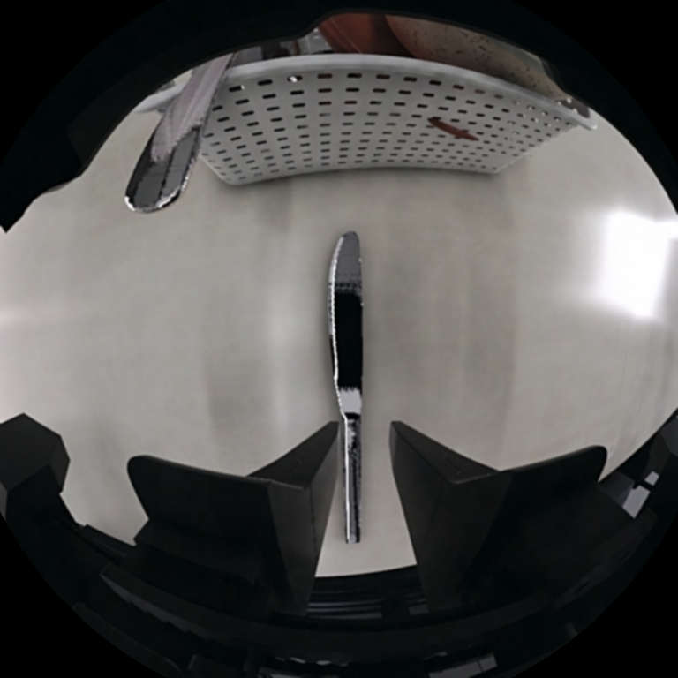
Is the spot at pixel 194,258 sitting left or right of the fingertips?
Left

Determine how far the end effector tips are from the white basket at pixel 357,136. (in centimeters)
13.4 cm

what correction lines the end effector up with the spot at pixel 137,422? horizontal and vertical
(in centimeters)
15.7 cm left, 2.7 cm down

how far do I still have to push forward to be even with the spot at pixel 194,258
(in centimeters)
4.2 cm

